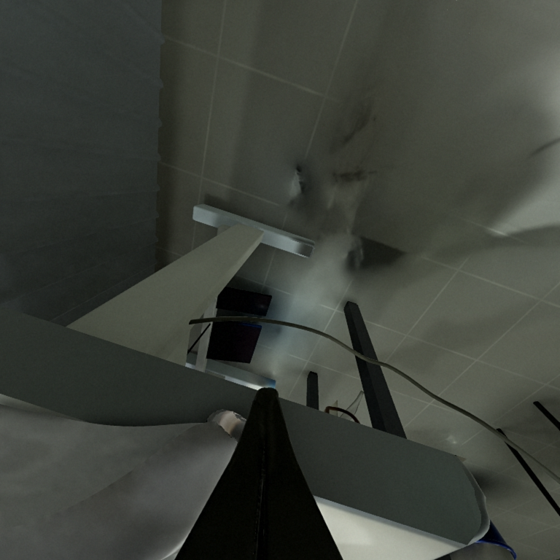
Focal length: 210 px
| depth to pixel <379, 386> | 540 millimeters. |
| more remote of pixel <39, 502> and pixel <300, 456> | Pixel <300, 456>. |
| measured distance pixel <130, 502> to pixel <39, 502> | 27 millimeters. |
